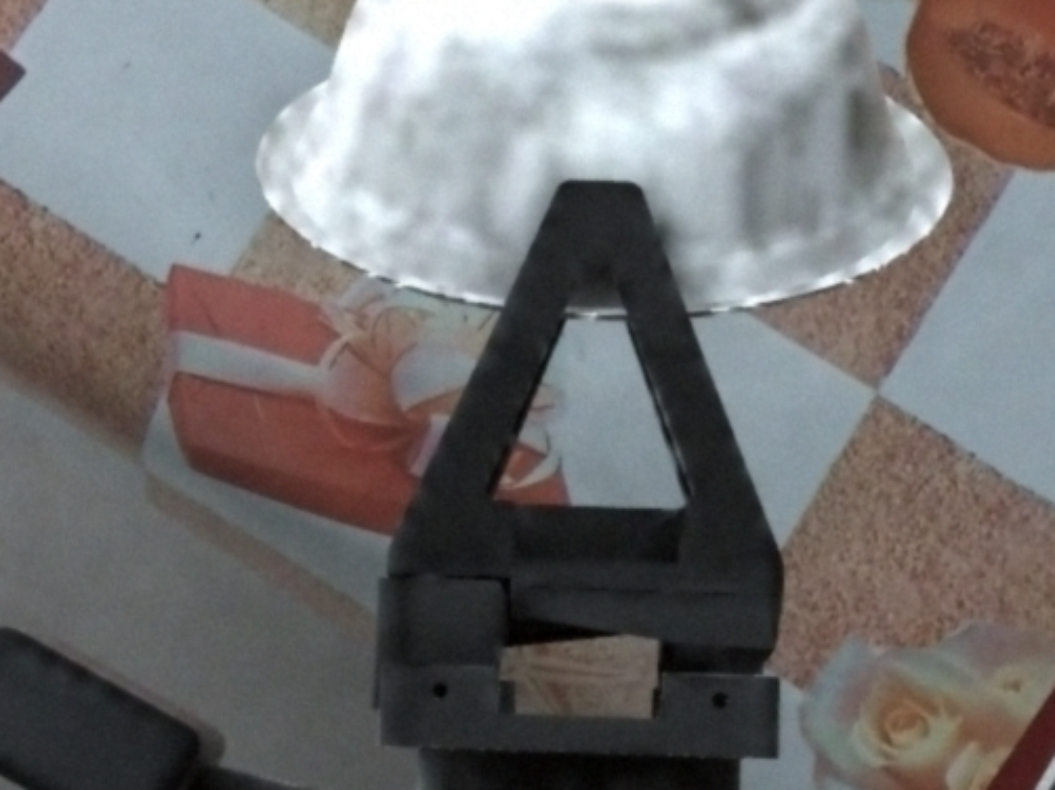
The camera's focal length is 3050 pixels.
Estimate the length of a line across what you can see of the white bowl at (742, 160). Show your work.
Real size ≈ 12.5 cm
Opposite edges: (305, 93), (909, 112)
Apparent size = √((909 − 305)² + (112 − 93)²) = 604 px
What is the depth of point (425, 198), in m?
0.557
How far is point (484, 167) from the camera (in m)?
0.551
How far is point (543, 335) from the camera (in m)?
0.535
